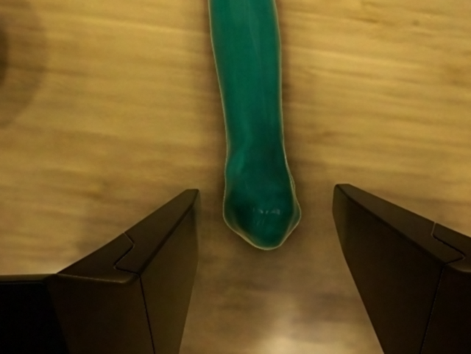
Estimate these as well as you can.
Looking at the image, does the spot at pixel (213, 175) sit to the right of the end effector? no
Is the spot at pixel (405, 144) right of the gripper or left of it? right
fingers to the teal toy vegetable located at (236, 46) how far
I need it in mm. 53 millimetres
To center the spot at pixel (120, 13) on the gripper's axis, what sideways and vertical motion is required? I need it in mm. left 56 millimetres, up 53 millimetres
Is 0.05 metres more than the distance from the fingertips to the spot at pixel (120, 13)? no
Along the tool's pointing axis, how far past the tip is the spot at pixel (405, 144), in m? 0.033 metres
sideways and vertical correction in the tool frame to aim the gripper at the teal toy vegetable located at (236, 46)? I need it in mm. left 9 millimetres, up 43 millimetres
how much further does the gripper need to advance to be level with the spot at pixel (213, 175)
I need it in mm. 23 millimetres
